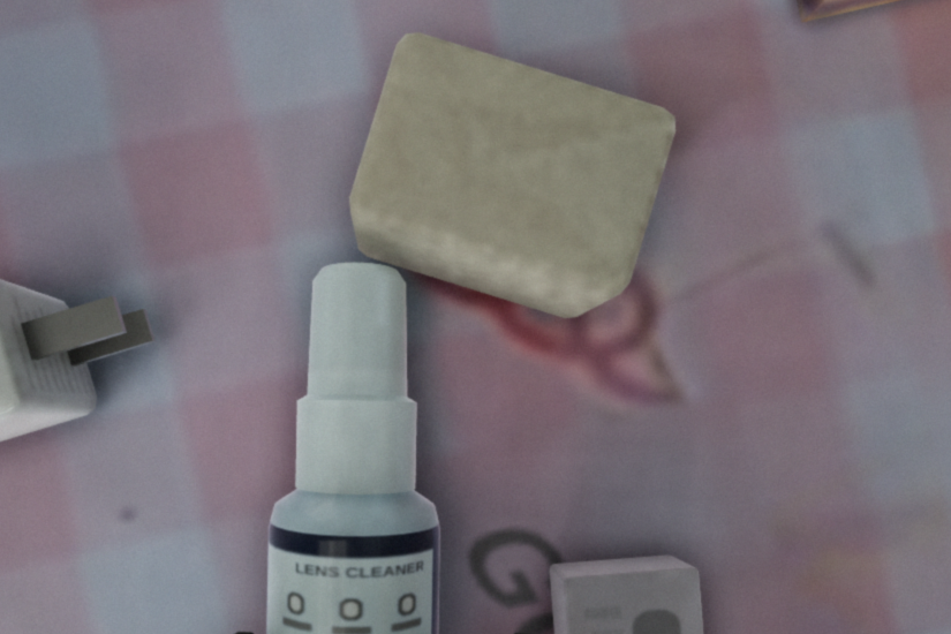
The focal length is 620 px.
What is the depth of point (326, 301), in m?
0.10
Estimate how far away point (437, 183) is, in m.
0.10
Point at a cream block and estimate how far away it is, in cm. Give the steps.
Location: (504, 194)
Endpoints: (367, 137), (647, 223)
Size in pixels = sqrt((647 - 367)**2 + (223 - 137)**2) = 293 px
Physical size ~ 4.7 cm
Distance = focal length * physical size / size in pixels = 620 * 4.7 / 293 = 9.9 cm
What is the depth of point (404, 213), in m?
0.10
